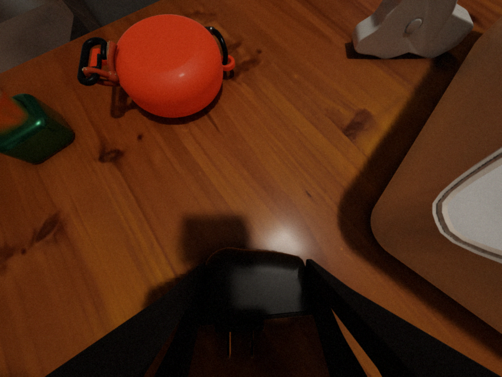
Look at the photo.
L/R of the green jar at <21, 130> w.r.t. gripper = left
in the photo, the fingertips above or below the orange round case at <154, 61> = below
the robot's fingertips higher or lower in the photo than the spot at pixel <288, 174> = lower
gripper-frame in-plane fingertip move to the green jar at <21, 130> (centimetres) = left: 16.0 and up: 7.8
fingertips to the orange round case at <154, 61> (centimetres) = 15.0
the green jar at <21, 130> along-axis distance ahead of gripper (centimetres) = 4.4
